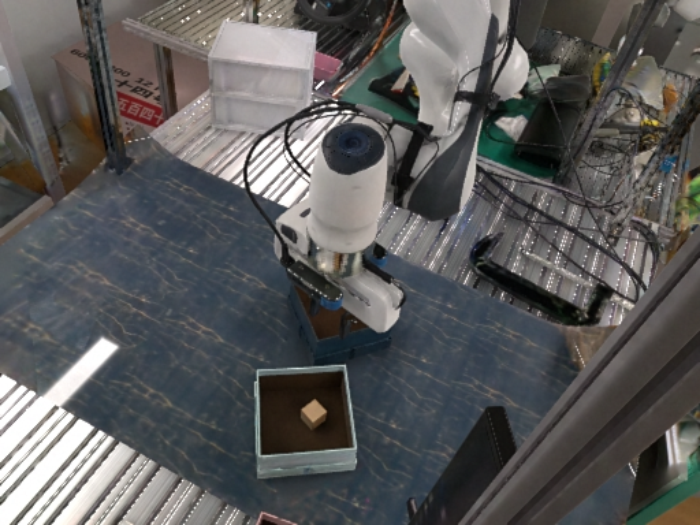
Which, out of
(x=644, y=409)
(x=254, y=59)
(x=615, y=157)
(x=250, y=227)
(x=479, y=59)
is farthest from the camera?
(x=615, y=157)

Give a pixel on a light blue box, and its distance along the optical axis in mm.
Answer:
(276,409), 965 mm

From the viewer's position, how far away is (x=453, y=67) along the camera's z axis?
1.095 m

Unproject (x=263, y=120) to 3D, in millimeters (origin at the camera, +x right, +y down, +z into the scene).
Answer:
(-215, -351, 1442)

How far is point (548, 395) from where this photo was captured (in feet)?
3.464

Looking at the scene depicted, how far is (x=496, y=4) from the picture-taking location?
38.14 inches

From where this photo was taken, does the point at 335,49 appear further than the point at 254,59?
Yes

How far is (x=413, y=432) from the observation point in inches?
38.40

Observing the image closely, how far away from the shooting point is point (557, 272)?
1270 millimetres

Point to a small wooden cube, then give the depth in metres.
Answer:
(313, 420), 0.928 metres

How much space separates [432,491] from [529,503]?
0.281 meters

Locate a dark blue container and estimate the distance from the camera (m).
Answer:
(301, 334), 1.051 m

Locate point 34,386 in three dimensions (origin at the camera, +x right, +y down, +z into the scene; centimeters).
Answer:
(-51.4, 20.2, 94.8)

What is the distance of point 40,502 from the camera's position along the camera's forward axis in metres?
0.836

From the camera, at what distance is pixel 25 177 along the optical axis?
2305mm

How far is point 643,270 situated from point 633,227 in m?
0.120

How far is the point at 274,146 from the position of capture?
144.0cm

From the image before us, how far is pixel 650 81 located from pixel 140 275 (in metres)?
1.779

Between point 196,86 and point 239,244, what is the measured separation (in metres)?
1.364

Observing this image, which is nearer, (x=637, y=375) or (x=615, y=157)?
(x=637, y=375)
